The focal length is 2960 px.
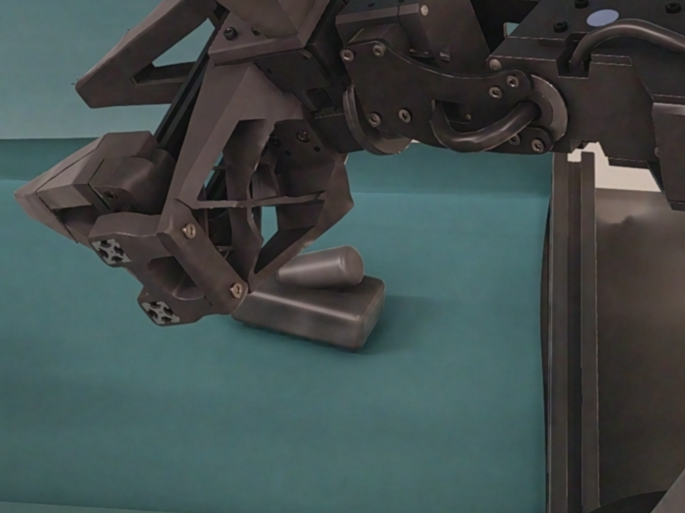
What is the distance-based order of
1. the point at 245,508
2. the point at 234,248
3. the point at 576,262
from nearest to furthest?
the point at 234,248 → the point at 245,508 → the point at 576,262

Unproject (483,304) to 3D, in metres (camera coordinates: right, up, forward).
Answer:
(0.064, -0.022, 1.344)

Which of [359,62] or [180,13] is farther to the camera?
[180,13]

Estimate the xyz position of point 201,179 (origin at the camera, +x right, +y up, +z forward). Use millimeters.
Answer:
(-45, 25, 953)

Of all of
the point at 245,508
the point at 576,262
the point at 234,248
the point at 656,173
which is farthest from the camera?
the point at 576,262

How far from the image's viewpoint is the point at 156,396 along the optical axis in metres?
1.278

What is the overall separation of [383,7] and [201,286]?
108 millimetres

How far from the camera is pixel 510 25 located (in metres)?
1.346

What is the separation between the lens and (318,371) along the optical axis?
1298 mm

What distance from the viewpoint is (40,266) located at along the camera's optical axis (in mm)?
1354

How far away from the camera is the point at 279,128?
97.6cm

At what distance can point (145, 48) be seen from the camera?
1.051m

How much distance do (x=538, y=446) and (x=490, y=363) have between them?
6.2cm

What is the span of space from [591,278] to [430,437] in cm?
12.5

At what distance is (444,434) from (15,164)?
28.3cm

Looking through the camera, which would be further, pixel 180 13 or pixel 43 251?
pixel 43 251

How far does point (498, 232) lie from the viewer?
54.82 inches

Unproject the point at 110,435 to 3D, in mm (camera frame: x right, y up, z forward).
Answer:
(-98, -76, 1254)

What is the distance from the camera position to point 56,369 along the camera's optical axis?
50.83 inches

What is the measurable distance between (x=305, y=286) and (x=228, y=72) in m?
0.351

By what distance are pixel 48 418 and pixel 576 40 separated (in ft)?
1.395

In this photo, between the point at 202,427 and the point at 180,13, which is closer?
the point at 180,13

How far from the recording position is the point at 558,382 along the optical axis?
1.271 meters
